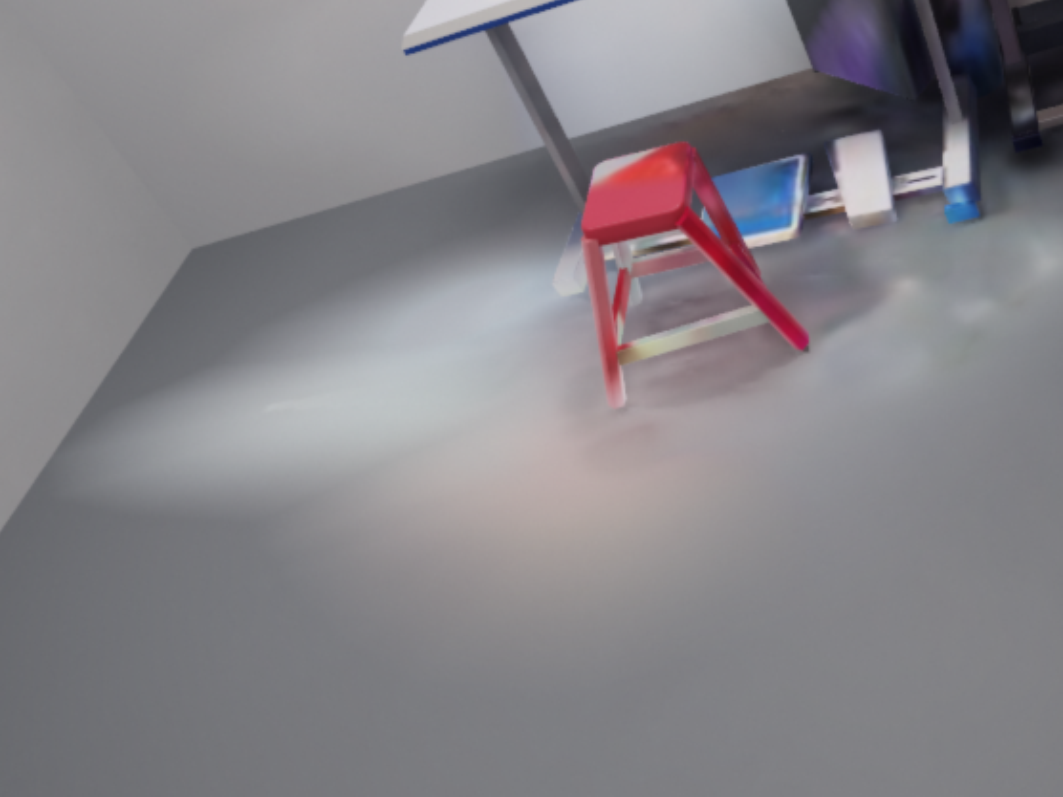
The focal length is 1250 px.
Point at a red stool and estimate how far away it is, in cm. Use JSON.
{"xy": [664, 195], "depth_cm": 262.0}
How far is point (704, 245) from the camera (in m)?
2.589
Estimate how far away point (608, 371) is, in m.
2.804
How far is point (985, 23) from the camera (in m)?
3.103
